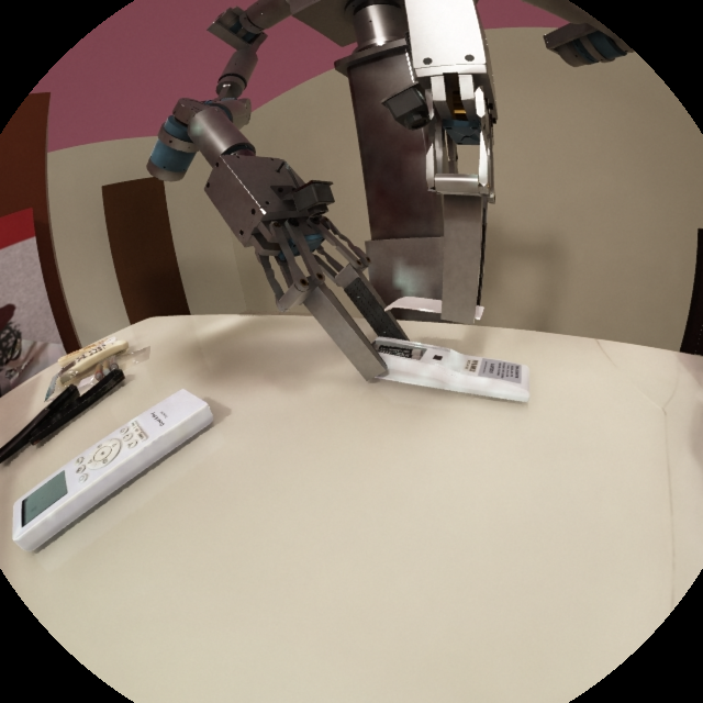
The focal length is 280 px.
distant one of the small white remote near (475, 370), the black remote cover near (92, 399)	the black remote cover
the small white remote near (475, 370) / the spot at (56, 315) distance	116.3 cm
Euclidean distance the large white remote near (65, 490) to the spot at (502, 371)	31.3 cm
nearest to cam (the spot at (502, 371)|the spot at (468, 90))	the spot at (468, 90)
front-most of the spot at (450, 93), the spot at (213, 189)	the spot at (450, 93)
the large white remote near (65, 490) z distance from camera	10.0 cm
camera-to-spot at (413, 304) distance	19.8 cm
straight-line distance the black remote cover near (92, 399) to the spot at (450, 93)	43.3 cm
